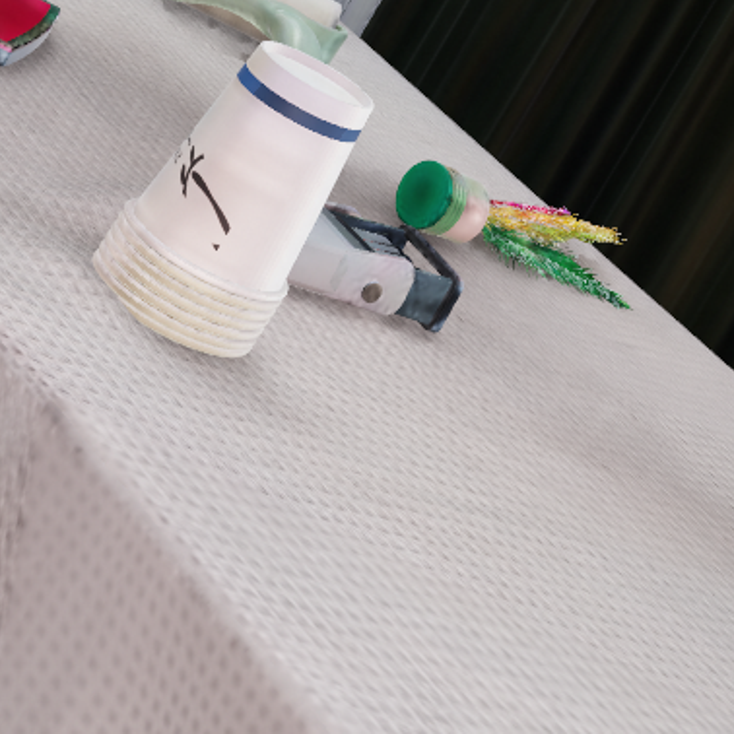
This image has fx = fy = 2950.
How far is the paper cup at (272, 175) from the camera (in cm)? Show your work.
Real size: about 6.1 cm
Endpoints: (188, 133), (324, 201)
Size in pixels = sqrt((324 - 188)^2 + (201 - 133)^2) = 152 px
Distance from the camera = focal length * real size / size in pixels = 2950 * 6.1 / 152 = 118.4 cm
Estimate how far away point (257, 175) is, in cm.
116.8
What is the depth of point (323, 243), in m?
1.329
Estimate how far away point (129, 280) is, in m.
1.176
